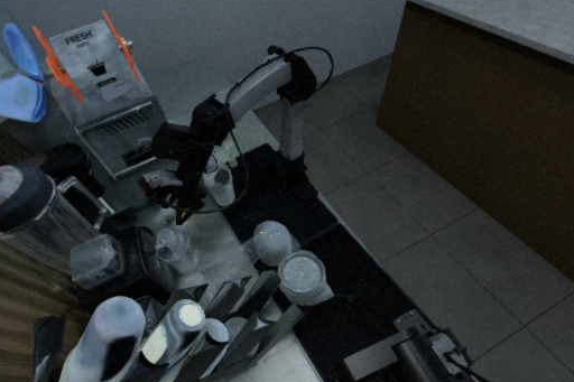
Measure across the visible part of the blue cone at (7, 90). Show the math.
Actual span ~ 8.4 cm
Edge pixels: (1, 115), (12, 75)
Span in the image = sqrt((12 - 1)**2 + (115 - 75)**2) = 41 px
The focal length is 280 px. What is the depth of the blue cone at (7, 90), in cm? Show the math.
Depth = focal length * actual span / span in the image = 280 * 8.4 / 41 = 57.4 cm
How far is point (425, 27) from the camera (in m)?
1.652
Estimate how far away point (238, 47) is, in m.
2.259
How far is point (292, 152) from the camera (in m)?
0.845
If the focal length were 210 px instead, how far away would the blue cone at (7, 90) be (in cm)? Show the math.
Depth = focal length * actual span / span in the image = 210 * 8.4 / 41 = 43.0 cm
